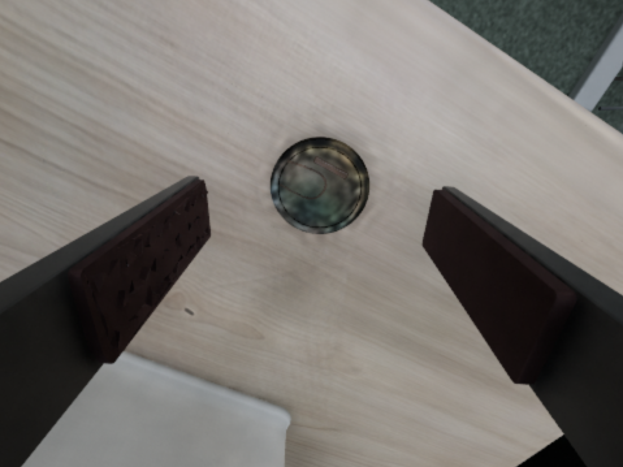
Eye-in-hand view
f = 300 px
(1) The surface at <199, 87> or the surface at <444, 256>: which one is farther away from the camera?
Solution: surface at <199, 87>
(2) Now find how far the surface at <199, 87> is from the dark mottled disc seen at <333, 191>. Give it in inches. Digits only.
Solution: 3.0
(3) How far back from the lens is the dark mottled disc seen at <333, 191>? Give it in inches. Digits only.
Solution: 5.9
